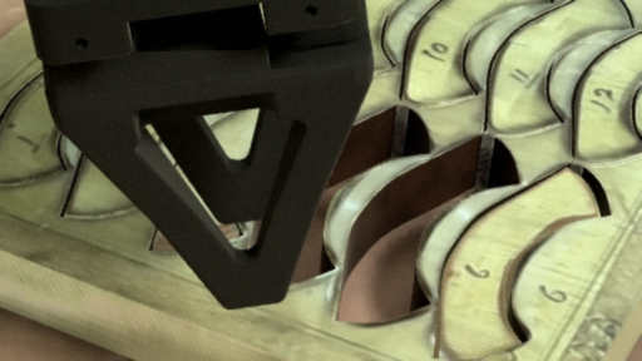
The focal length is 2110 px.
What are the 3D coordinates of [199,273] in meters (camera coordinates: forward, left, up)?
(0.477, 0.027, -0.021)

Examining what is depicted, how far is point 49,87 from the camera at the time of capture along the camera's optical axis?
1.413ft

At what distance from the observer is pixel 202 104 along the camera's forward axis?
1.454 feet

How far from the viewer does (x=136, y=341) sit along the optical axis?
548 millimetres

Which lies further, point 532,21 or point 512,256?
point 532,21

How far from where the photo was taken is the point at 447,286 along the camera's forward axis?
55.5cm

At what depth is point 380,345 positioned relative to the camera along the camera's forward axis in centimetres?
53.4

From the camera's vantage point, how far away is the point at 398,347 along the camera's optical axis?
534 mm

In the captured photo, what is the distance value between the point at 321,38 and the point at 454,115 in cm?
19.1

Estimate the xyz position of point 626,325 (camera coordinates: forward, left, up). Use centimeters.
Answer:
(55.0, -8.0, -3.8)

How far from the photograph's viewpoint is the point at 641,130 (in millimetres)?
622

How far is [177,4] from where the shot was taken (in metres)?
0.406

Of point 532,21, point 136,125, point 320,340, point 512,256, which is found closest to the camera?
point 136,125

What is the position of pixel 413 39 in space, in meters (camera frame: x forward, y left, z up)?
(0.653, -0.029, 0.044)

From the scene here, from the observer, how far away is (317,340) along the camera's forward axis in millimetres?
534

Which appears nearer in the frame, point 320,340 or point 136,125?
point 136,125

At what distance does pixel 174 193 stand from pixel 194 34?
0.040 meters

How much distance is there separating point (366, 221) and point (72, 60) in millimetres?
189

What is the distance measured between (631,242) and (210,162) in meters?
0.134

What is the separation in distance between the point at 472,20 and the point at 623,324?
5.86 inches

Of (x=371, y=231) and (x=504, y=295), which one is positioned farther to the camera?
(x=371, y=231)

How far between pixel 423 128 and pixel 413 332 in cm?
9.6

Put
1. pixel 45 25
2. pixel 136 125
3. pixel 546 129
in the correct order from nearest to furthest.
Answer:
1. pixel 45 25
2. pixel 136 125
3. pixel 546 129
